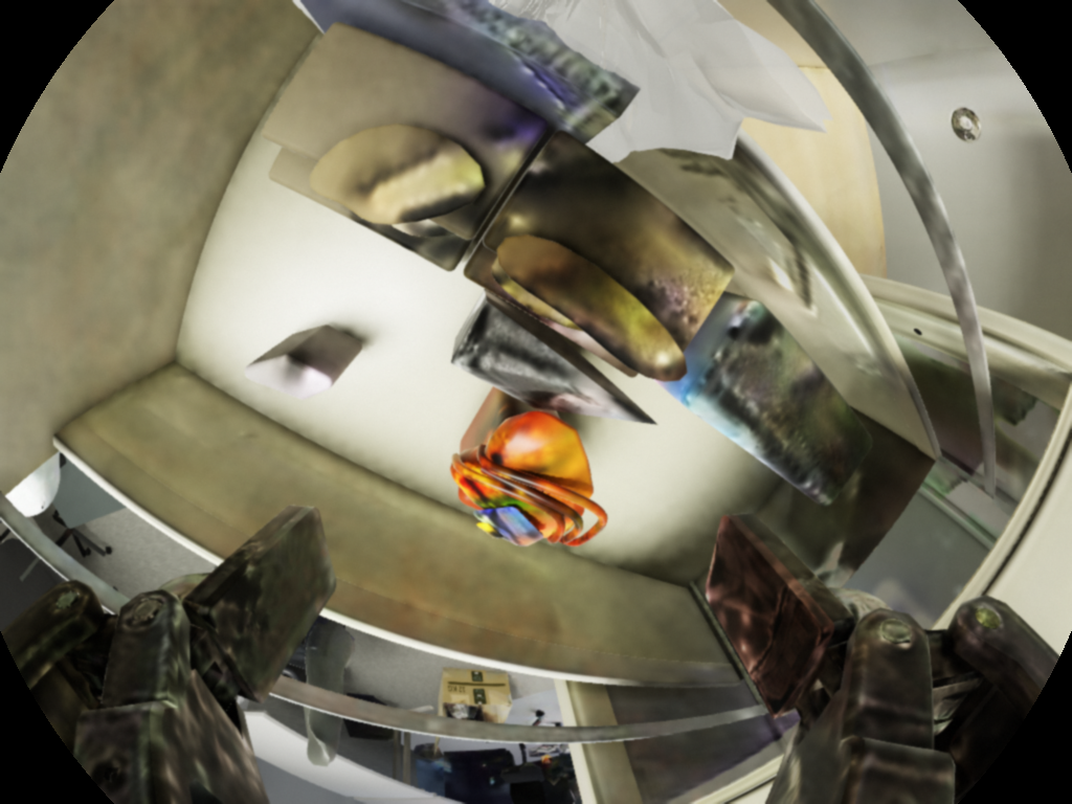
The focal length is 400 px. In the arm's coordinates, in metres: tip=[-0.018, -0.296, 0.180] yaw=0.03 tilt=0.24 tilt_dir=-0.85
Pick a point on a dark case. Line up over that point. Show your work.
Dark case: at (810, 429)
Where the gripper would land: (488, 353)
Gap right in the image: about 0.235 m
Gap up in the image: about -0.057 m
Image right, in the arm's axes = (cos(yaw), sin(yaw)) = (cos(0.03), sin(0.03)) = (1.000, 0.030)
Image up, in the arm's axes = (-sin(yaw), cos(yaw)) = (-0.030, 1.000)
Move = gap right * image right + gap up * image up = 0.235 * (1.000, 0.030) + (-0.057) * (-0.030, 1.000) = (0.237, -0.050) m
Target = tip + move = (-0.018, -0.296) + (0.237, -0.050) = (0.219, -0.346) m
Length of the move = sqrt(0.237^2 + (-0.050)^2) = 0.242 m
Lined up before moving (within 0.02 m)? 0.242 >= 0.02, so no
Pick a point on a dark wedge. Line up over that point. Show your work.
Dark wedge: at (498, 352)
Where the gripper would land: (488, 353)
Gap right in the image: about 0.005 m
Gap up in the image: about 0.001 m
Image right, in the arm's axes = (cos(yaw), sin(yaw)) = (cos(0.03), sin(0.03)) = (1.000, 0.030)
Image up, in the arm's axes = (-sin(yaw), cos(yaw)) = (-0.030, 1.000)
Move = gap right * image right + gap up * image up = 0.005 * (1.000, 0.030) + 0.001 * (-0.030, 1.000) = (0.005, 0.001) m
Target = tip + move = (-0.018, -0.296) + (0.005, 0.001) = (-0.013, -0.295) m
Length of the move = sqrt(0.005^2 + 0.001^2) = 0.005 m
Lined up before moving (within 0.02 m)? 0.005 < 0.02, so yes
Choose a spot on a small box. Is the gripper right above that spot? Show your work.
Small box: at (328, 355)
Where the gripper would land: (488, 353)
Gap right in the image: about -0.107 m
Gap up in the image: about -0.003 m
Image right, in the arm's axes = (cos(yaw), sin(yaw)) = (cos(0.03), sin(0.03)) = (1.000, 0.030)
Image up, in the arm's axes = (-sin(yaw), cos(yaw)) = (-0.030, 1.000)
Move = gap right * image right + gap up * image up = -0.107 * (1.000, 0.030) + (-0.003) * (-0.030, 1.000) = (-0.107, -0.006) m
Target = tip + move = (-0.018, -0.296) + (-0.107, -0.006) = (-0.125, -0.302) m
Length of the move = sqrt((-0.107)^2 + (-0.006)^2) = 0.107 m
Lined up (within 0.02 m)? 0.107 >= 0.02, so no
